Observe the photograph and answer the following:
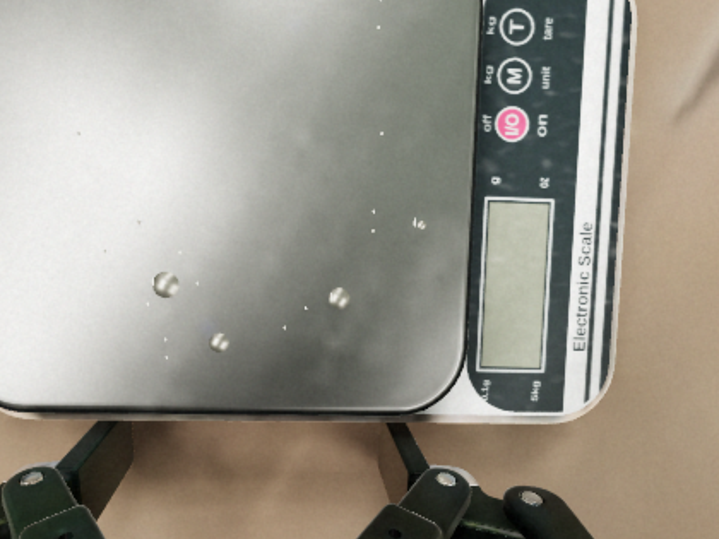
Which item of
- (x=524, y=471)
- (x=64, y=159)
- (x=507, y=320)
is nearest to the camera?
(x=64, y=159)

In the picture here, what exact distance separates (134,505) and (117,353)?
0.070m

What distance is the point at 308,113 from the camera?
115mm

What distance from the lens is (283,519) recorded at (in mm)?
144

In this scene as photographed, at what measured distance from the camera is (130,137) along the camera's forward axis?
0.350 feet

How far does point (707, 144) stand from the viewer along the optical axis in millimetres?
175

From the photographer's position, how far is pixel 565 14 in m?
0.143

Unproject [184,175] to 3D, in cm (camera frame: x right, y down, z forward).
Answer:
(-4.8, -2.5, 10.9)

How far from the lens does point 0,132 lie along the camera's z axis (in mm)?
101

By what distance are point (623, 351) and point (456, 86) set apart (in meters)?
0.118

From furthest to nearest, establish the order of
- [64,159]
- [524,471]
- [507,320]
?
[524,471]
[507,320]
[64,159]

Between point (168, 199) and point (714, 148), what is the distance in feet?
0.638

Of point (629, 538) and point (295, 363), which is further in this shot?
point (629, 538)

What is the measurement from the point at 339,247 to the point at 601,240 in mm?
86

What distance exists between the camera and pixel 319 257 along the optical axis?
0.115 meters

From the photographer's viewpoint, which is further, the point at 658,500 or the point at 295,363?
the point at 658,500

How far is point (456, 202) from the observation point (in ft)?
0.402

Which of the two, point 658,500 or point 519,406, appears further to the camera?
point 658,500

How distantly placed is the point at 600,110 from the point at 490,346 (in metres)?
0.081

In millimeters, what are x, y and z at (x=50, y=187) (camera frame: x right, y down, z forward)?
(-82, -22, 103)

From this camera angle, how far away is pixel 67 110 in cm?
10.4

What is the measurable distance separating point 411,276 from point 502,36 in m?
0.080

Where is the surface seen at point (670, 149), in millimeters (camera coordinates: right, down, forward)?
(112, -43, 173)
